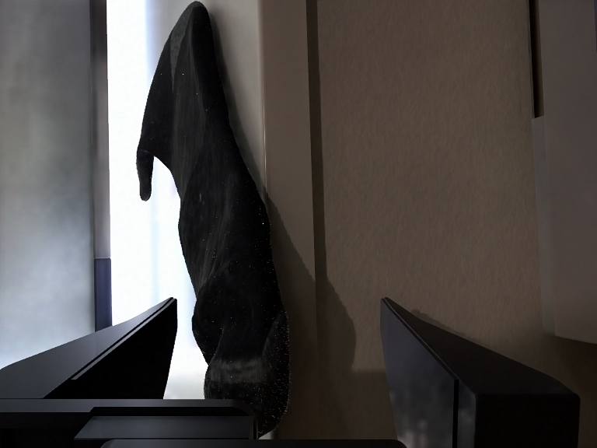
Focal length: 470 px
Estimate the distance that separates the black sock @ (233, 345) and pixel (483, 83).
about 0.197 metres
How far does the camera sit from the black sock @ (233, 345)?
about 0.137 metres
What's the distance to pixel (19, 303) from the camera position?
about 0.476 metres
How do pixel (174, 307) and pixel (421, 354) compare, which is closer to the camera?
pixel (421, 354)
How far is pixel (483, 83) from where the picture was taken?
about 0.251 metres
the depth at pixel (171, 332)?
about 0.160 metres
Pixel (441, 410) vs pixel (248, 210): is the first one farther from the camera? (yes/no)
no
